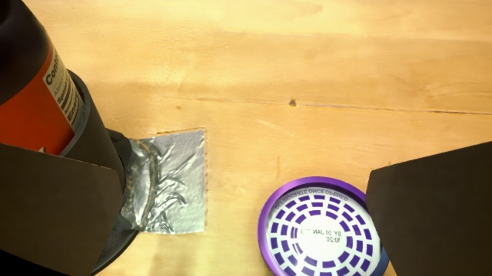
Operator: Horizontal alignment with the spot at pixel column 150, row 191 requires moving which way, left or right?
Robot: left
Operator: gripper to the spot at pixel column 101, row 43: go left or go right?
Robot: left
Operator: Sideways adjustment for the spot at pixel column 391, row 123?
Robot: 0.095 m to the right
